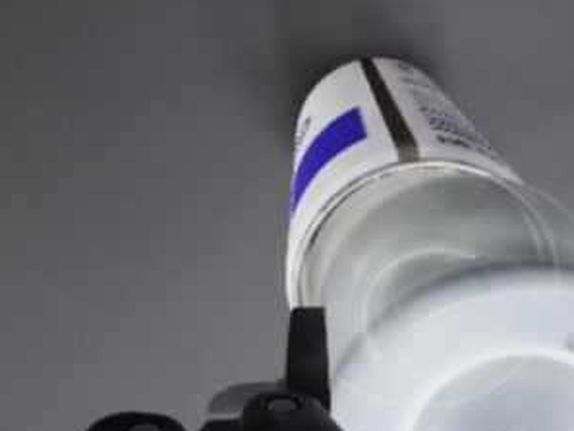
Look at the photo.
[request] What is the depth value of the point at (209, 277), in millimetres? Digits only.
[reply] 368
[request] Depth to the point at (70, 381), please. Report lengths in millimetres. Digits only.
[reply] 384
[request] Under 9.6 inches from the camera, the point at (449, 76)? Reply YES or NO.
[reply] NO
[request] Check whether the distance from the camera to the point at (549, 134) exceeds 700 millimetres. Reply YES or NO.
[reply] NO
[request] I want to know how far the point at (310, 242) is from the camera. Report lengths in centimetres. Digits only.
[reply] 19.2
